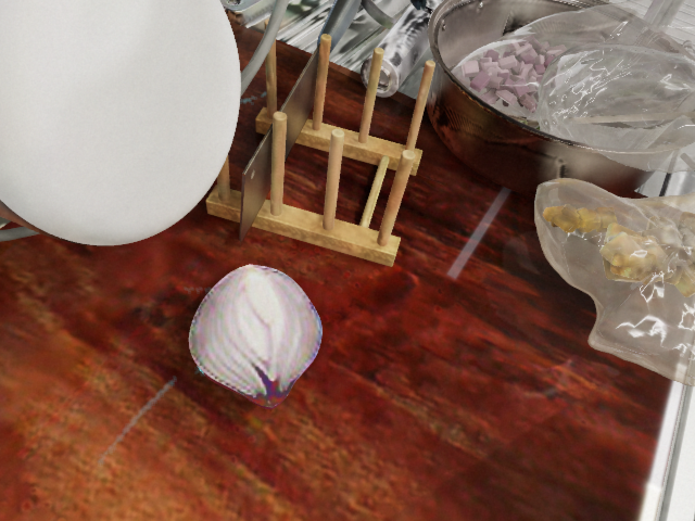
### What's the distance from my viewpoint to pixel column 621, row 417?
About 367 mm.

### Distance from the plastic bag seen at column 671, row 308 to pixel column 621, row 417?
About 83 mm.

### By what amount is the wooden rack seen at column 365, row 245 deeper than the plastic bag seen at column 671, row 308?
About 66 mm.

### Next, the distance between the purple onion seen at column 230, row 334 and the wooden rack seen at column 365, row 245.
About 134 mm.

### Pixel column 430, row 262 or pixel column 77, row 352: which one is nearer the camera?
Pixel column 77, row 352.

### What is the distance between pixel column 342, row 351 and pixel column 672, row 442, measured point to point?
About 235 mm.

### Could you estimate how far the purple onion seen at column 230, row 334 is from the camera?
About 328 mm.

